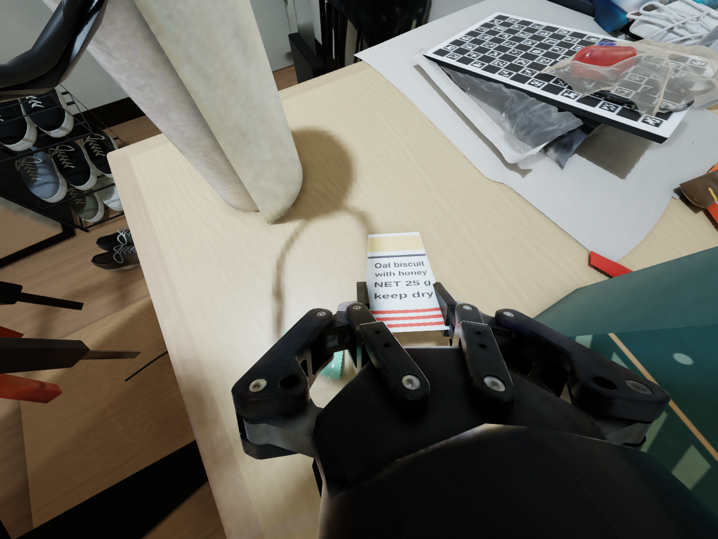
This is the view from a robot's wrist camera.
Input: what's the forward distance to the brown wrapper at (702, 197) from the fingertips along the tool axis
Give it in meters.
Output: About 0.116 meters, forward only.
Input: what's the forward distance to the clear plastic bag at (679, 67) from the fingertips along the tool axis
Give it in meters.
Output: About 0.137 meters, forward only.
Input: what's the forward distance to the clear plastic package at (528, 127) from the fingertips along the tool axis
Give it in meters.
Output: About 0.147 meters, forward only.
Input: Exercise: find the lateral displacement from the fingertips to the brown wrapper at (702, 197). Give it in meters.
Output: 0.362 meters right, more or less.
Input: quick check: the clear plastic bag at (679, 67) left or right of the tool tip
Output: right
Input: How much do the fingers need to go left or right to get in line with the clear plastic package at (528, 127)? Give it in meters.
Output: It's 0.167 meters right.
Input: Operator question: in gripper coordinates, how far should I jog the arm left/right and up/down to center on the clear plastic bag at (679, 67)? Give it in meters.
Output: It's 0.304 meters right and 0.193 meters up in the gripper's frame.
